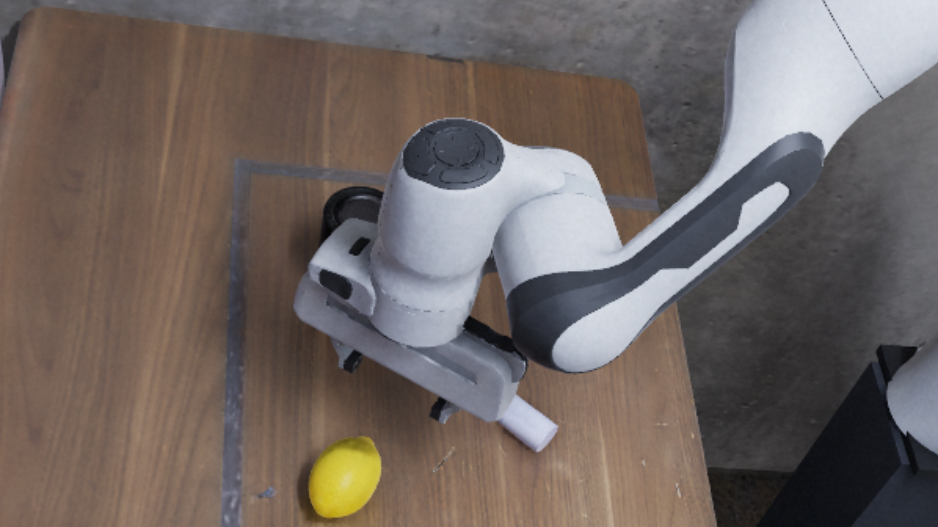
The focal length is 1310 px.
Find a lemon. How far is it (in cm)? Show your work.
Position in the image: (350, 485)
Edges: (345, 437), (345, 516)
Size in the image = 516 − 437 = 79 px
Actual size ≈ 7.2 cm
Depth = focal length × actual size / size in the image = 1310 × 7.2 / 79 = 119.4 cm
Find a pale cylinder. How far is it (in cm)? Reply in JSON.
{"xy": [515, 421], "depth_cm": 129.4}
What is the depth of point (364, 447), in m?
1.196
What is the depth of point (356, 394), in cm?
129.7
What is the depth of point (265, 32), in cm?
156.8
